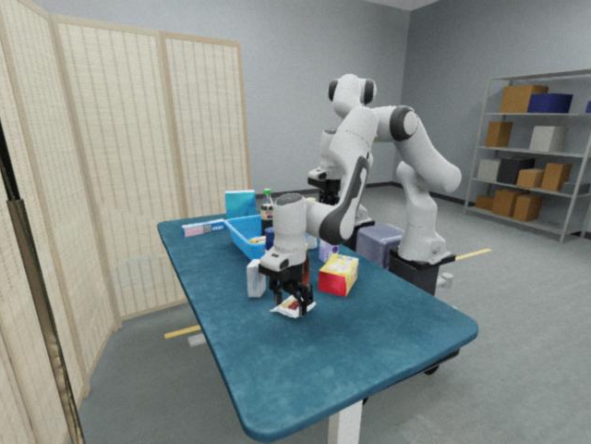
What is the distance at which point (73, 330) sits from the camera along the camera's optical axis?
1.451 m

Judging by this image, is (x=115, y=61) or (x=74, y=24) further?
(x=115, y=61)

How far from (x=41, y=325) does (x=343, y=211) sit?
66.8 centimetres

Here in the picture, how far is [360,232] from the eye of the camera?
5.244ft

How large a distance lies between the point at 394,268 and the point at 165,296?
1.535 metres

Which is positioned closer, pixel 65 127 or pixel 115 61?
pixel 65 127

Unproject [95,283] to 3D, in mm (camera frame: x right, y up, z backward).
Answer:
(-1071, -331, -1753)

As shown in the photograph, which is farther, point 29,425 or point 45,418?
point 45,418

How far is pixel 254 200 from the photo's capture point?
175.6 cm

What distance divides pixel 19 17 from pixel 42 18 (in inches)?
8.75

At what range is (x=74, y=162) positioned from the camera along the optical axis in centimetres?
160.5

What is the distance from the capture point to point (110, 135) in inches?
67.76

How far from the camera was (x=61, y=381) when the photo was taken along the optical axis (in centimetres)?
64.3

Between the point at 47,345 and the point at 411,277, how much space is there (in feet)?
3.725

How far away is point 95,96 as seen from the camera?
1638 millimetres

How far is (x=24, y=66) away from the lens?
1215 millimetres

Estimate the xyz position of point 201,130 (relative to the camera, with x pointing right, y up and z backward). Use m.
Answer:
(-0.564, 0.552, -1.968)

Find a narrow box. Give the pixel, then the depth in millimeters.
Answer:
[205,228], 1587 millimeters
